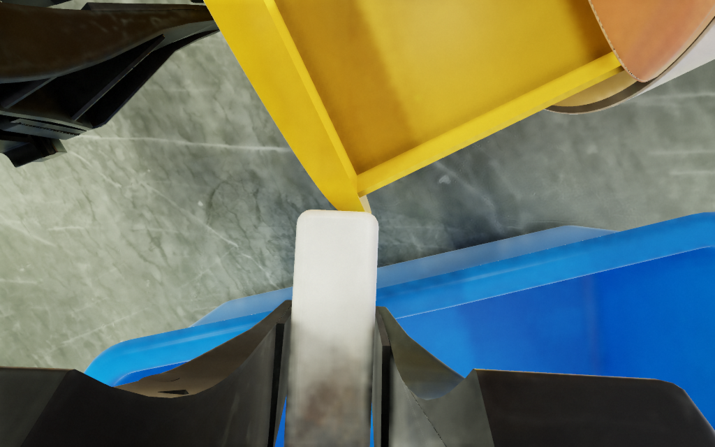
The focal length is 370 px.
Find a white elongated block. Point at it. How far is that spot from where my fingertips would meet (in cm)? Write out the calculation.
Where the fingertips would meet: at (336, 298), depth ≈ 14.3 cm
White elongated block: at (347, 299), depth ≈ 12.1 cm
Forward = object depth - fingertip depth = 12.1 - 14.3 = -2.2 cm
Right of the fingertips ≈ 0.5 cm
Down from the fingertips ≈ -0.4 cm
Distance = √(forward² + right² + down²) = √((-2.2)² + 0.5² + (-0.4)²) = 2.3 cm
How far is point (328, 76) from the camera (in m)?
0.20
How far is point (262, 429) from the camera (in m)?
0.11
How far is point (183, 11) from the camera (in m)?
0.14
